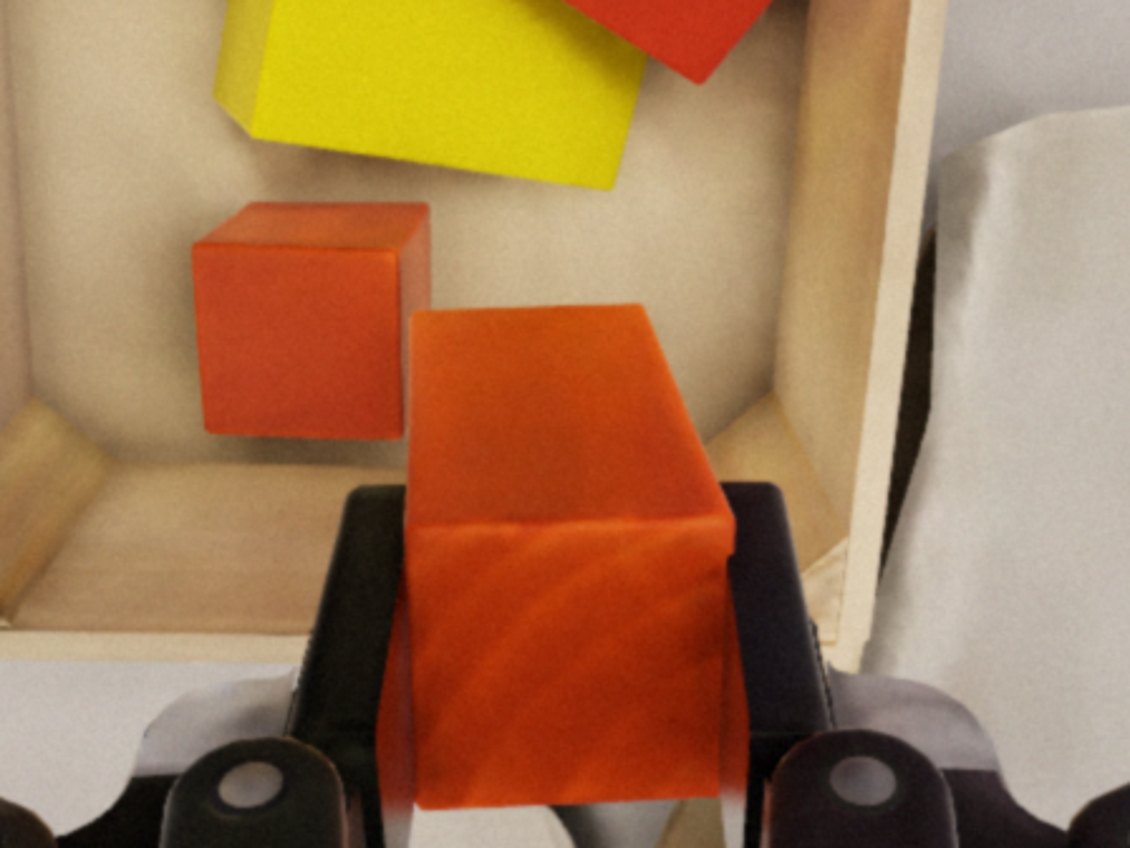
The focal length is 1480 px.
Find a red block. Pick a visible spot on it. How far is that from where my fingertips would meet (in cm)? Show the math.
Where the fingertips would meet: at (566, 554), depth ≈ 14.6 cm
Red block: at (563, 576), depth ≈ 12.7 cm
Ahead = object depth - fingertip depth = 12.7 - 14.6 = -1.9 cm
Right of the fingertips ≈ 0.0 cm
Down from the fingertips ≈ -0.1 cm
Total distance = √(ahead² + right² + down²) = √((-1.9)² + 0.0² + (-0.1)²) = 1.9 cm
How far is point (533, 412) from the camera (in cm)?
14.9
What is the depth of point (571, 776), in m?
0.134
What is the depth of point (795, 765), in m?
0.102
